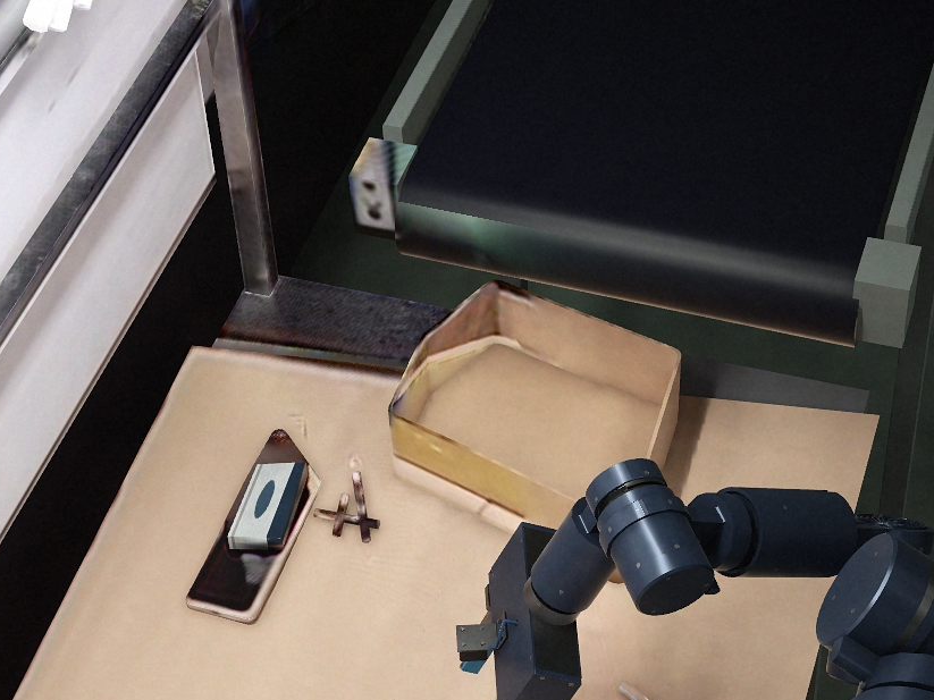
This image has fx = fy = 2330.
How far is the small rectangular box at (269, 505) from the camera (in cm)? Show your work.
Actual size ~ 5.4 cm
Edge pixels: (244, 497), (295, 514)
Apparent size = sqrt((295 - 244)**2 + (514 - 497)**2) = 54 px
Distance = focal length * actual size / apparent size = 2330 * 5.4 / 54 = 233.0 cm
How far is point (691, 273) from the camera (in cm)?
217.7
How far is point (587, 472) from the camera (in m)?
2.370
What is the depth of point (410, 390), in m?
2.377
